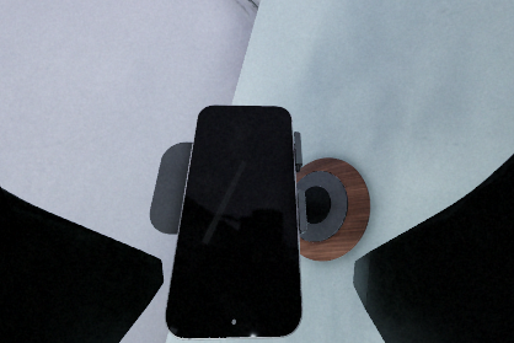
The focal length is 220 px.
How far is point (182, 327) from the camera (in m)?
0.110
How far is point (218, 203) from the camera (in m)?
0.137
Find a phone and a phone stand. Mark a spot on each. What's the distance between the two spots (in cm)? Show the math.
Phone: pixel (224, 267), depth ≈ 12.2 cm
Phone stand: pixel (330, 205), depth ≈ 18.9 cm
Offset across the image ≈ 7.9 cm
Depth offset = 18.9 − 12.2 = 6.7 cm
Straight-line distance = √(offset across the image² + depth offset²) = √(7.9² + 6.7²) = 10.4 cm
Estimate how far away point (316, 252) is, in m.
0.190
